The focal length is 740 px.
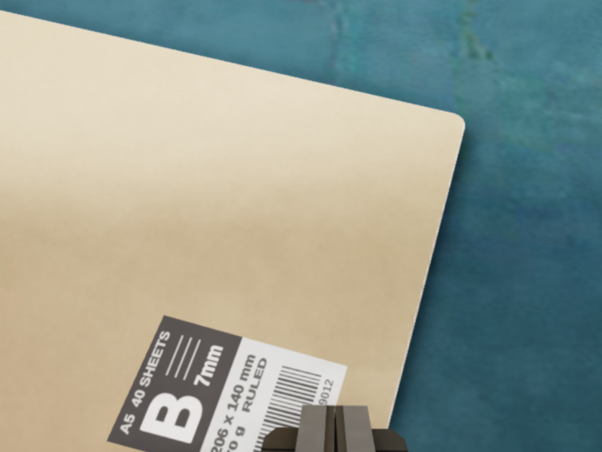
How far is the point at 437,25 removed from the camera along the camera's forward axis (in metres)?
0.267

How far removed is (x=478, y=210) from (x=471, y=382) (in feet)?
0.183

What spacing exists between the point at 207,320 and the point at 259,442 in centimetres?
3.7

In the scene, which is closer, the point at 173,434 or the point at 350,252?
the point at 173,434

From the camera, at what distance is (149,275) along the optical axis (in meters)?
0.213

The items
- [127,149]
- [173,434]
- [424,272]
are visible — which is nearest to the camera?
[173,434]

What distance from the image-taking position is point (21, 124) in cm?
23.9

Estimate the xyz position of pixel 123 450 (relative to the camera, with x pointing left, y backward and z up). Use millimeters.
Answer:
(45, -189, -57)

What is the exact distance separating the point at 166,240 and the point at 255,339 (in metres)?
0.041

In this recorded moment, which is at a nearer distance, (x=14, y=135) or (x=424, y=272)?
(x=424, y=272)

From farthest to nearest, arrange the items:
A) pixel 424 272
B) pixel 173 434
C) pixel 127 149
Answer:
1. pixel 127 149
2. pixel 424 272
3. pixel 173 434

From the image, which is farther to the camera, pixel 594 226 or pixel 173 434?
pixel 594 226

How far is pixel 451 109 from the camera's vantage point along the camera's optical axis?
0.249m

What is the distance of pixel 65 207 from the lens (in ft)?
0.735

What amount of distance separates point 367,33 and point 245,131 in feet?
0.212

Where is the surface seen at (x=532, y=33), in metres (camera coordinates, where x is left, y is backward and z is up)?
(-0.083, -0.265, 0.069)

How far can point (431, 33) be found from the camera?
0.266 meters

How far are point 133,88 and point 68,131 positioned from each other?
2.5cm

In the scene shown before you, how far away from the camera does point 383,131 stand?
234 millimetres

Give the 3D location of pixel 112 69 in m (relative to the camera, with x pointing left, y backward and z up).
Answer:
(0.062, -0.249, 0.052)

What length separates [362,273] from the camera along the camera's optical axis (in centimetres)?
21.1

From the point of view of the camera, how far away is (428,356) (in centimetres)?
20.8
